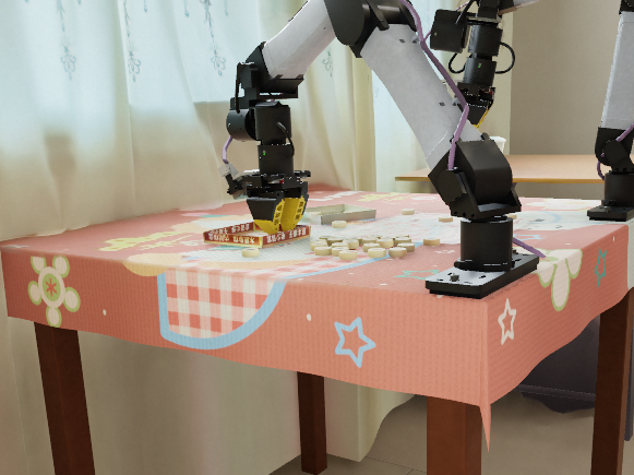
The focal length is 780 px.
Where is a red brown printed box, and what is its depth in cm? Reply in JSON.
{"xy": [220, 236], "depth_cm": 125.7}
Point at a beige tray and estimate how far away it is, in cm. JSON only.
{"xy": [368, 213], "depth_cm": 147.3}
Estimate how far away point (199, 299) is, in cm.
108.9
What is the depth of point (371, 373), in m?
0.952
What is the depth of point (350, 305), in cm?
95.1
